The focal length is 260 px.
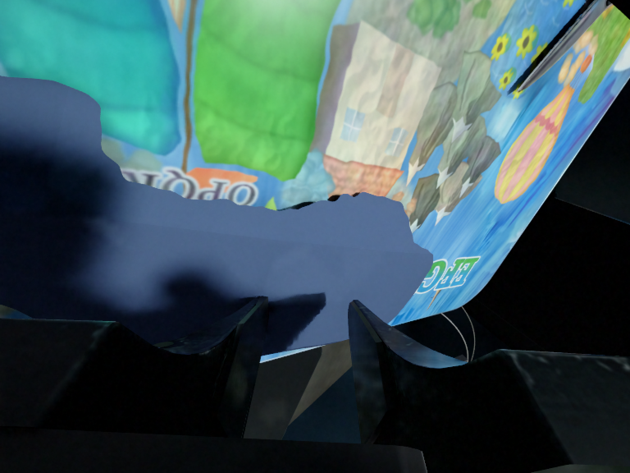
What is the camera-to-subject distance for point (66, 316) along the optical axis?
3.85 inches

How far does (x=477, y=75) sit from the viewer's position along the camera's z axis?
0.17 meters

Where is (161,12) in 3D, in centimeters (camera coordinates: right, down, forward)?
(-5.2, -7.5, 8.7)

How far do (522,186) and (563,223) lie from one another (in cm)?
115.4

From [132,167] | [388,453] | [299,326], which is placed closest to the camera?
[388,453]

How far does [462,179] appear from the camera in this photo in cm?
21.5

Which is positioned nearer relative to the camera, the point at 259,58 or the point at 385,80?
the point at 259,58

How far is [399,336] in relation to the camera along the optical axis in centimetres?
9.1

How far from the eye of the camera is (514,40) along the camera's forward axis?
0.543ft

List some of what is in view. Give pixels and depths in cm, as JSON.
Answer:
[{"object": "black handled scissors", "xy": [599, 8], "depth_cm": 17.5}]

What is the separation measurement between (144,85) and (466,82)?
0.586 feet

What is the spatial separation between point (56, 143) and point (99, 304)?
0.06m

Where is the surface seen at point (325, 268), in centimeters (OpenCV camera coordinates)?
(0.6, 1.9, 15.3)

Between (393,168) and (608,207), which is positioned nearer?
(393,168)

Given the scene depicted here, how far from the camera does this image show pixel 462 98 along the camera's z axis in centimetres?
17.0

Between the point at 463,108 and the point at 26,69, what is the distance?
0.21 metres

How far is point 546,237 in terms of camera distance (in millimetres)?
1086

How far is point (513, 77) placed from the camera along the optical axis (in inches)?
7.17
